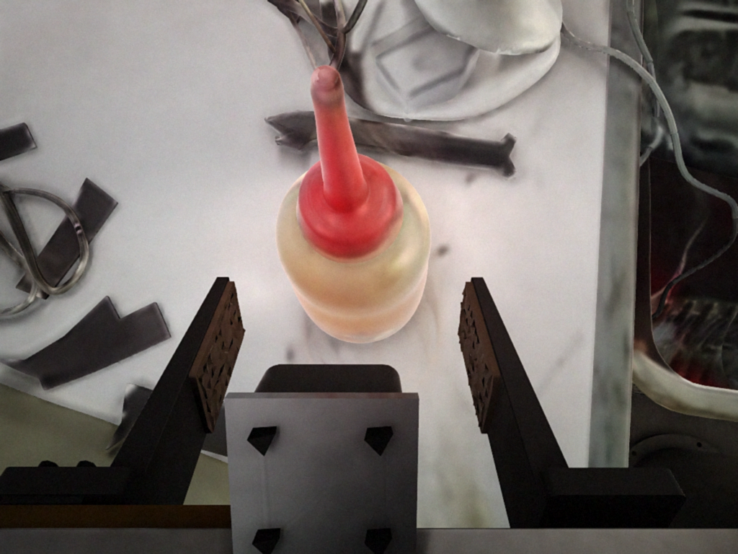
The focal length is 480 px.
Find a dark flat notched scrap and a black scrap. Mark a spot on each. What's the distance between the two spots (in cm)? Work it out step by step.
Dark flat notched scrap: pixel (82, 346), depth ≈ 24.7 cm
Black scrap: pixel (65, 244), depth ≈ 26.2 cm
Offset in the image plane ≈ 5.6 cm
Depth offset = 26.2 - 24.7 = 1.5 cm
Straight-line distance = √(offset in the image plane² + depth offset²) = √(5.6² + 1.5²) = 5.8 cm
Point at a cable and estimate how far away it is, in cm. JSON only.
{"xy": [660, 94], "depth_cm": 28.6}
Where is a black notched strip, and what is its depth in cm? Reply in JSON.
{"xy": [419, 141], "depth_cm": 27.3}
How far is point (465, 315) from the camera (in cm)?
16.4
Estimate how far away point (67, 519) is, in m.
0.091
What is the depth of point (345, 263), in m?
0.159
